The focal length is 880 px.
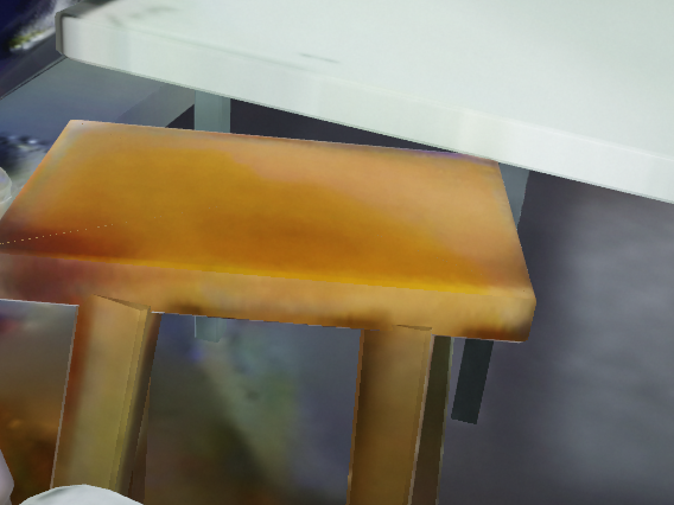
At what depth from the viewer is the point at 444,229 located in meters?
0.548

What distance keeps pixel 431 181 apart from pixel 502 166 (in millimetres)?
530

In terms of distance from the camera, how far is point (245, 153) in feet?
2.002

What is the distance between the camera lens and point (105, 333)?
51.7 centimetres

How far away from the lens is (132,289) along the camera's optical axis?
1.654ft

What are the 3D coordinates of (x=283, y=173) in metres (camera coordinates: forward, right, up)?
(0.591, -0.036, 0.053)

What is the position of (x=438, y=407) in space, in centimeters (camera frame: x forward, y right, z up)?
(73.0, 8.4, -12.6)

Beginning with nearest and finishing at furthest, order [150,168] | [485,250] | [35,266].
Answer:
[35,266] < [485,250] < [150,168]

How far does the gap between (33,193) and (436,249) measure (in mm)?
245

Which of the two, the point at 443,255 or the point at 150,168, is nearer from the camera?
the point at 443,255

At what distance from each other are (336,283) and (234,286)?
57 mm

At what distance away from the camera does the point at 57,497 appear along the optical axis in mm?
217

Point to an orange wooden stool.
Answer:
[375,209]

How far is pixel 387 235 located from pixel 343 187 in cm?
6.0

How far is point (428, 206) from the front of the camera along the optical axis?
569mm

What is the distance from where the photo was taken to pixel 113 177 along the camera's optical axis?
57.0 cm

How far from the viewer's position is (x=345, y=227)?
1.778 ft

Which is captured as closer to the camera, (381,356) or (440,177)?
(381,356)
